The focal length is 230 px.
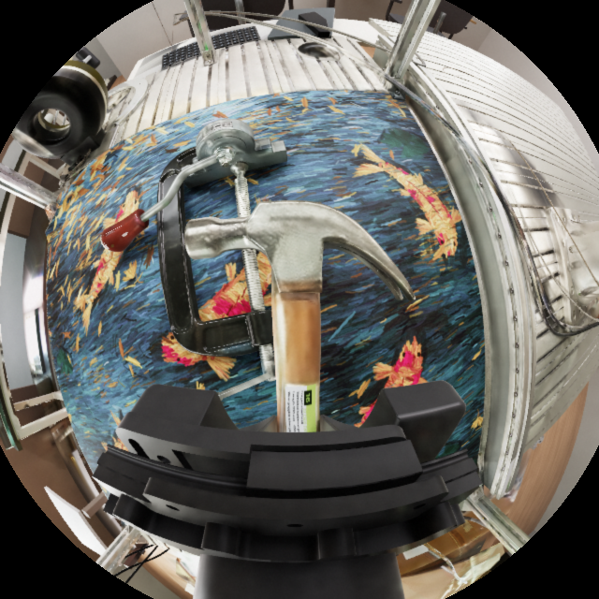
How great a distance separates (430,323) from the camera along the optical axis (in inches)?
10.70

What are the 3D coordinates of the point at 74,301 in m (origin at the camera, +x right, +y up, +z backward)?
(-0.401, -0.004, -0.269)

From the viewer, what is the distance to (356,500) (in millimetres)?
23

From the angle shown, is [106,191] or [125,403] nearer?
[125,403]

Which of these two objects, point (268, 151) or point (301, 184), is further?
point (301, 184)

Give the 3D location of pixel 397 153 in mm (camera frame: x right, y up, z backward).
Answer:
(153, 228, -287)

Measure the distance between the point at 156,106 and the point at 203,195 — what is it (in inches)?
12.78

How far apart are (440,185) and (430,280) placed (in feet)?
0.526

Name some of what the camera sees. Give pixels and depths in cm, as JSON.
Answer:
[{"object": "metal clamp", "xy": [216, 136], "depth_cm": 20.0}, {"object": "hammer", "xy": [302, 238], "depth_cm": 11.9}]

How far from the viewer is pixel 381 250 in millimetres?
117

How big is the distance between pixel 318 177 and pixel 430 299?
22.4 cm

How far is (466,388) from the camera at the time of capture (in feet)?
0.874

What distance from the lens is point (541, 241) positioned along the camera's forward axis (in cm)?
21.4

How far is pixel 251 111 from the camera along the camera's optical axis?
0.290m

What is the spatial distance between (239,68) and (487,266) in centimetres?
61.2

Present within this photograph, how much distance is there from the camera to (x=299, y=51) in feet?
0.974

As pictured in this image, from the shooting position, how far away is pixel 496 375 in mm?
266
